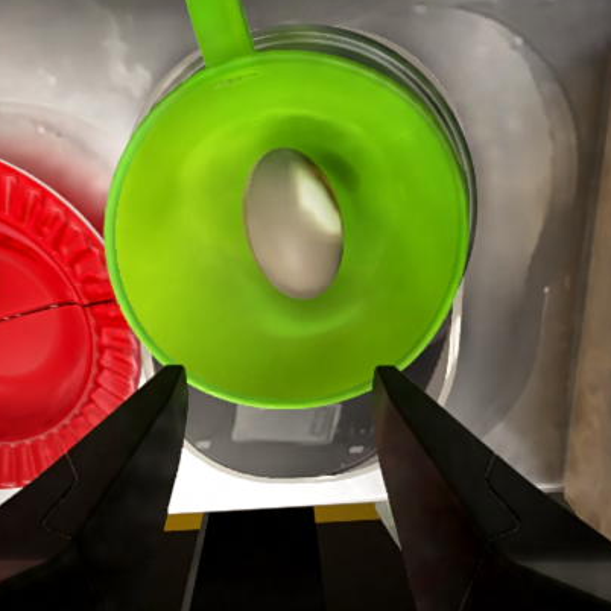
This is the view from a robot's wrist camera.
I'm curious how long the egg located at (289, 260) is. Report lengths in cm. Roughly is fine. Don't use digits. five centimetres
If I'm looking through this camera, how far away is the egg located at (289, 260)? Report lengths in cm. Roughly is fine. Don't use digits. seventeen centimetres
To pick up the egg located at (289, 260), how wide is it across? Report lengths in cm. Roughly is fine. Don't use digits. four centimetres
